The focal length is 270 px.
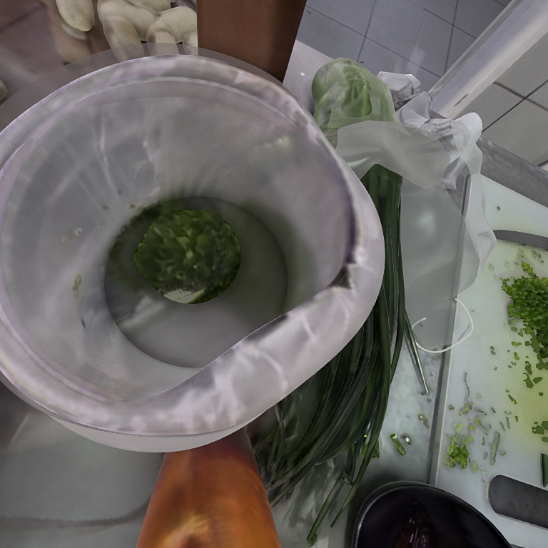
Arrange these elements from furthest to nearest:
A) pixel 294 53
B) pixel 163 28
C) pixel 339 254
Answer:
pixel 294 53 > pixel 163 28 > pixel 339 254

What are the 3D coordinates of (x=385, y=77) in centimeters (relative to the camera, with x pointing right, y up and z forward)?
(14.1, 24.8, 33.7)

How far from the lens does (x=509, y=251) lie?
343 mm

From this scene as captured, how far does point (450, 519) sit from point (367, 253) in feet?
0.859

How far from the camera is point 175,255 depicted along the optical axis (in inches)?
7.03

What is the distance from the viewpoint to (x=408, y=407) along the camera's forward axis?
10.68 inches

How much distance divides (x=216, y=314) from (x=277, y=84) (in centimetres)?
15.2

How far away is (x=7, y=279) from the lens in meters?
0.100

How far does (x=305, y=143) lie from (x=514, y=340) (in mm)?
346

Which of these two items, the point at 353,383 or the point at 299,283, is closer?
the point at 299,283

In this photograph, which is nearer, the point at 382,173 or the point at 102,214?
the point at 102,214

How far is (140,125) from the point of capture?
0.142 m

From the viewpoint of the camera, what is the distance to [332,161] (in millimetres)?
133

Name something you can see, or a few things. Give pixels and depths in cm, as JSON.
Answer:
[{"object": "knife", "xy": [525, 236], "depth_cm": 34.9}]

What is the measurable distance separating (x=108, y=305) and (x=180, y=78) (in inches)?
5.93

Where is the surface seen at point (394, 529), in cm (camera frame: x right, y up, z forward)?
(10.2, -21.7, 22.7)

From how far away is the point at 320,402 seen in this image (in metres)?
0.211

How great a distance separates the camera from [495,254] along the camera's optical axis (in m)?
0.337
